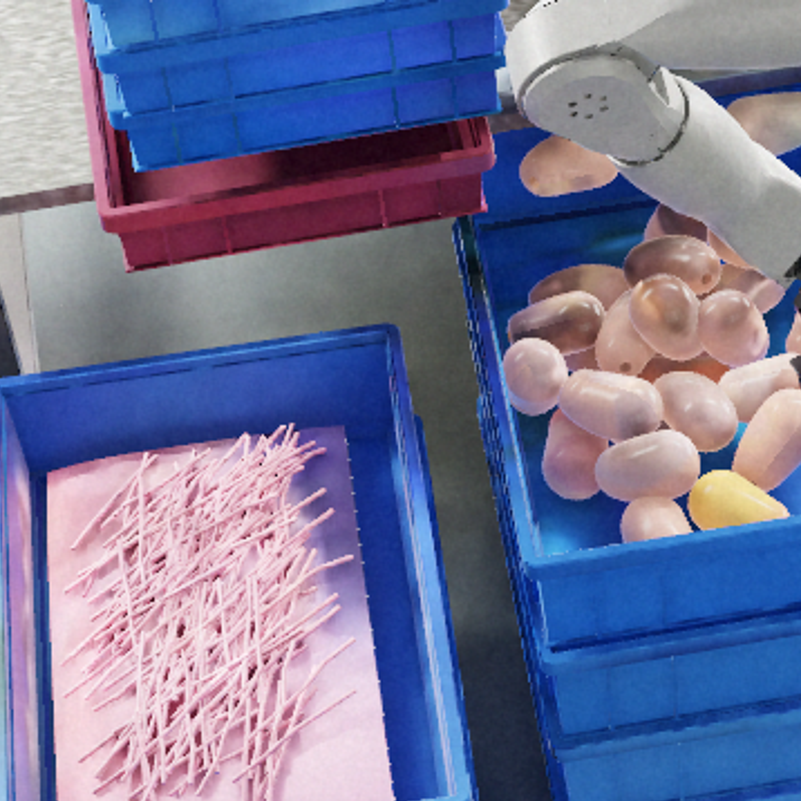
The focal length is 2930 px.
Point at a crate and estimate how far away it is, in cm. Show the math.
Position in the image: (166, 68)
Edge pixels: (96, 60), (500, 57)
Span in pixels = √((500 - 96)² + (60 - 57)²) = 404 px
Real span ≈ 38.3 cm
Depth = focal length × real span / span in pixels = 2930 × 38.3 / 404 = 277.8 cm
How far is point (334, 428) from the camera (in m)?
3.18
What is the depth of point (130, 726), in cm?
286.8
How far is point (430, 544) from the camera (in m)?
2.94
